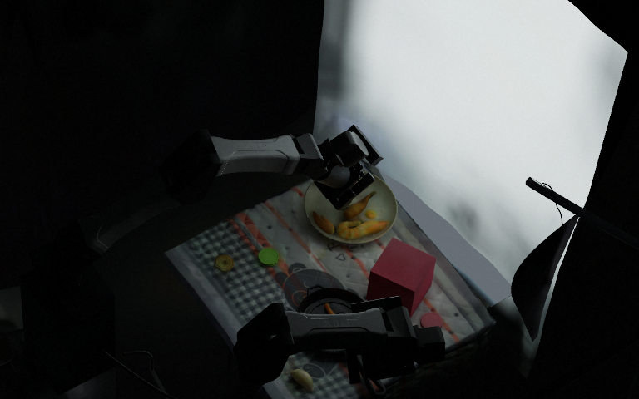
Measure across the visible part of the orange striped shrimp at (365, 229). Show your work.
True size ~ 9.9 cm
Endpoints: (337, 231), (384, 228)
Apparent size = sqrt((384 - 337)**2 + (231 - 228)**2) = 47 px
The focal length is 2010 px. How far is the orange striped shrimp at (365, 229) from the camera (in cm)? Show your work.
Distance = focal length * true size / apparent size = 2010 * 9.9 / 47 = 423.4 cm
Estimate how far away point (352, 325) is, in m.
3.54
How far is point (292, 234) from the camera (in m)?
4.19
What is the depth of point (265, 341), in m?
3.54
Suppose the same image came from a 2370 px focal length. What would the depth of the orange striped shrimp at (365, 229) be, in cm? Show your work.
Distance = focal length * true size / apparent size = 2370 * 9.9 / 47 = 499.2 cm
